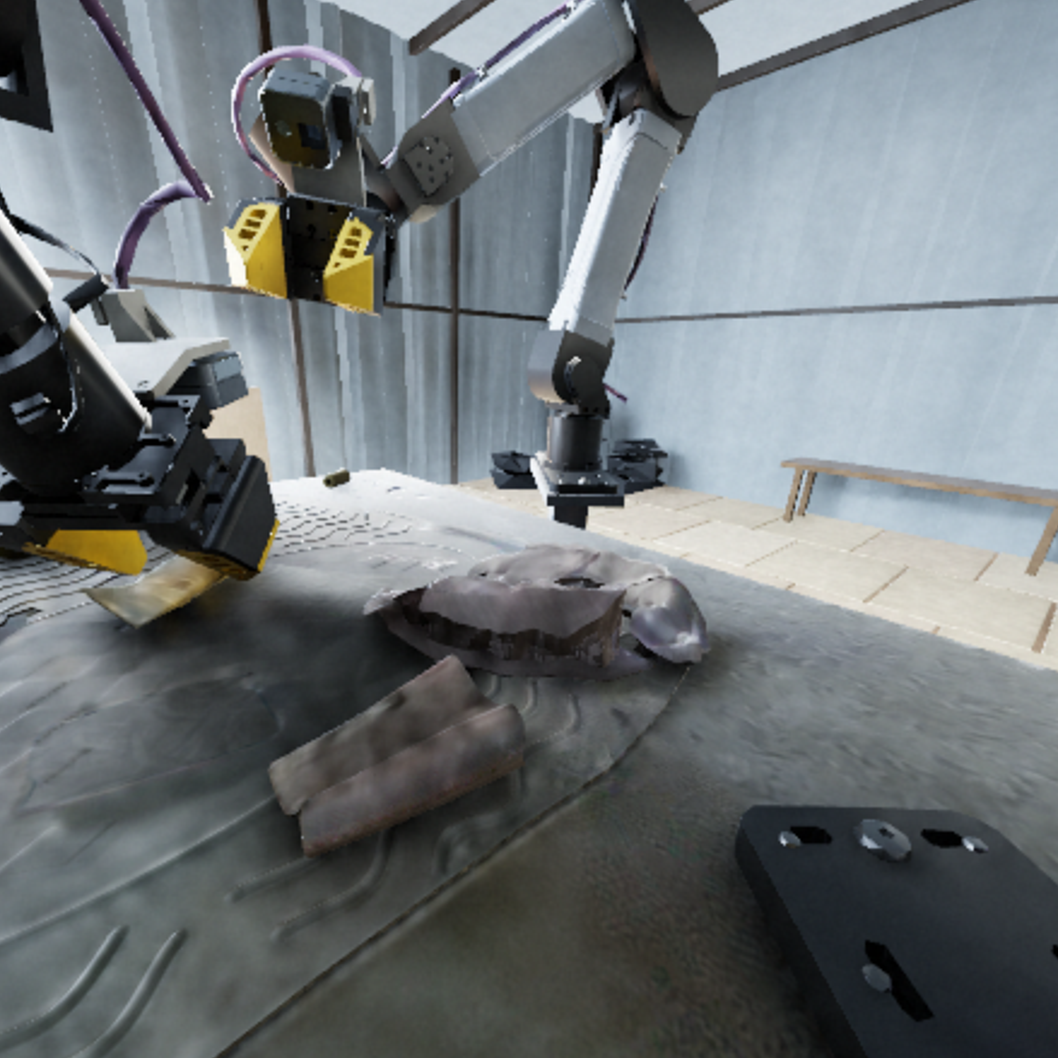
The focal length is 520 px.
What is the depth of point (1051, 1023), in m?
0.10
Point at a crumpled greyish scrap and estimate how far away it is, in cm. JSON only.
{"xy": [492, 610], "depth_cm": 22.6}
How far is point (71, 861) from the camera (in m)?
0.14
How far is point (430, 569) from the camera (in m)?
0.34
